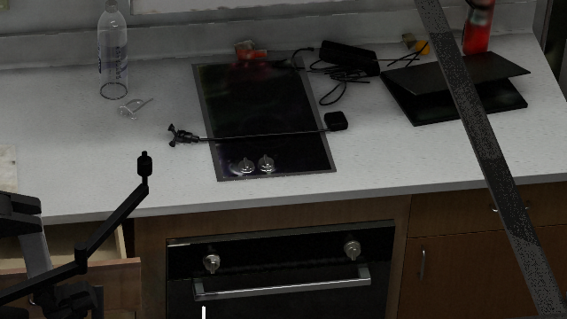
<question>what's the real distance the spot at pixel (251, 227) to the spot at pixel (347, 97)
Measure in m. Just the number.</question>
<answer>0.49</answer>
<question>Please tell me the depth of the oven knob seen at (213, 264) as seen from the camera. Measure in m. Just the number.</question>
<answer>4.40</answer>
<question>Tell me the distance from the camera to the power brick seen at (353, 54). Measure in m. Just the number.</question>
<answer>4.75</answer>
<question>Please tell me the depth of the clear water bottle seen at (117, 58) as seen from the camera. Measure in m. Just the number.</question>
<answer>4.52</answer>
